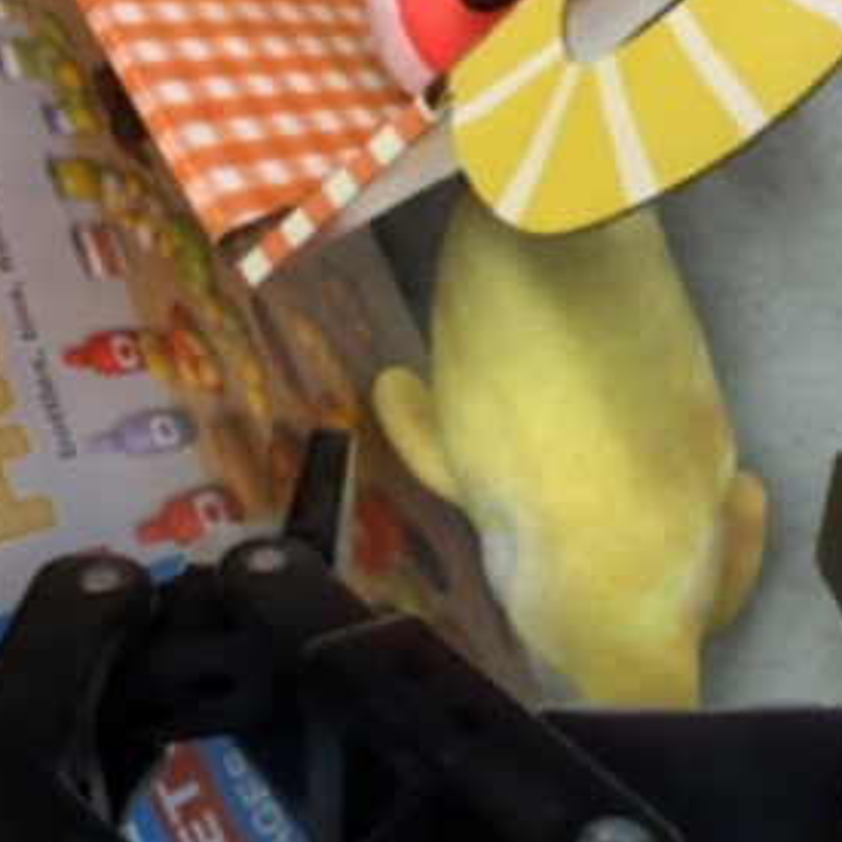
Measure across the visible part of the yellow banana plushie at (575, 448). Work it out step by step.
Real size ~ 6.1 cm
Opposite edges: (447, 500), (718, 391)
Size in pixels = sqrt((718 - 447)**2 + (500 - 391)**2) = 292 px
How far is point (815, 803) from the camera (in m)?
0.087
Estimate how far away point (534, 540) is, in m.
0.203
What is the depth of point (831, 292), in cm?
22.4
